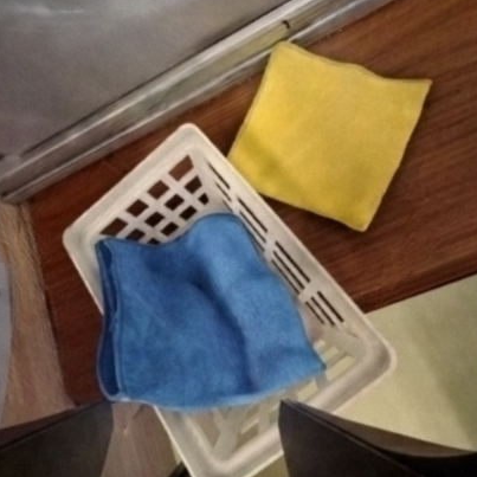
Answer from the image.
Is the white plastic basket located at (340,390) on the gripper's right or left side?
=> right
End effector frame, image vertical: up or down toward the yellow cloth located at (324,120)?
=> up
Ignoring left-right and up-down, how far ahead of the fingers along the gripper's pointing direction is the yellow cloth located at (324,120), in m? Digits only.
=> 0.15
Relative to the fingertips, is point (381,216) or point (341,408) nearer?
=> point (341,408)
From the tips of the fingers, how far forward along the approach axis is the blue cloth located at (210,311), in m? Digits only.
=> 0.07
